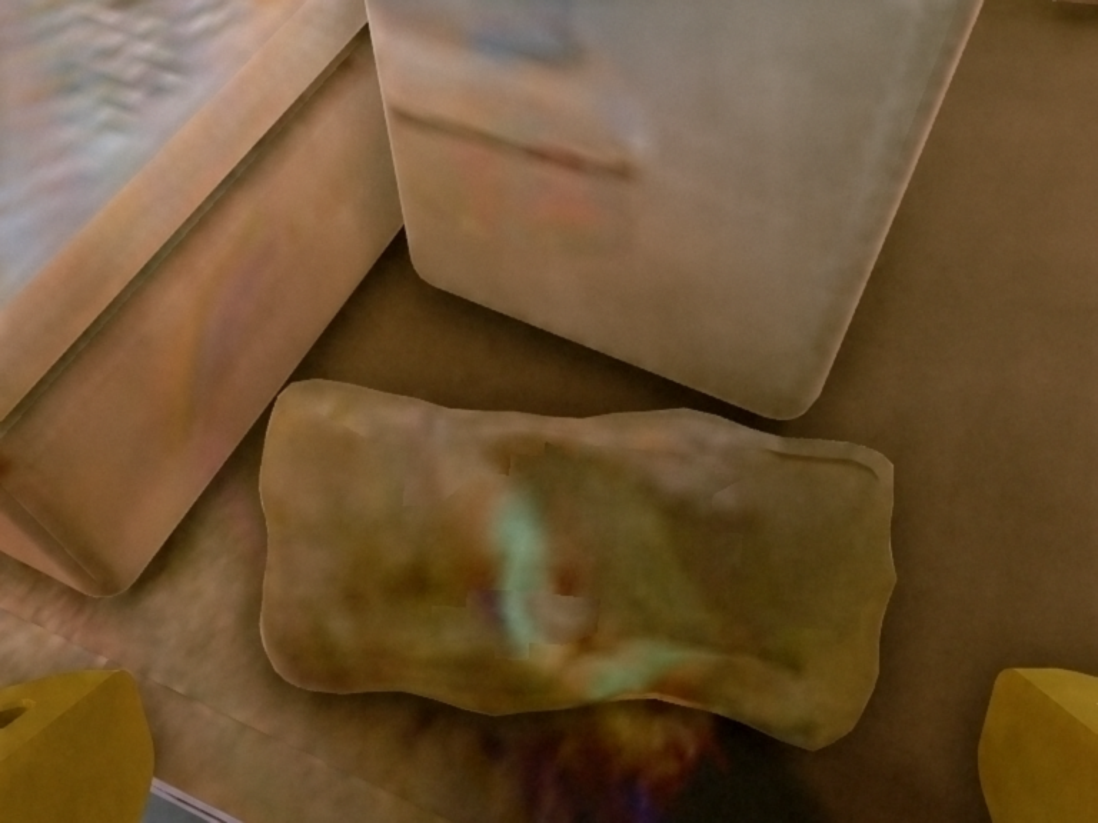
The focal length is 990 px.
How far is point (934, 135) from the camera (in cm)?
15.5
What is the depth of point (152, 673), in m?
0.112
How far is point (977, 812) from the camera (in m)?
0.102
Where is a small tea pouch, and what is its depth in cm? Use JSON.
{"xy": [721, 519], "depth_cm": 9.8}
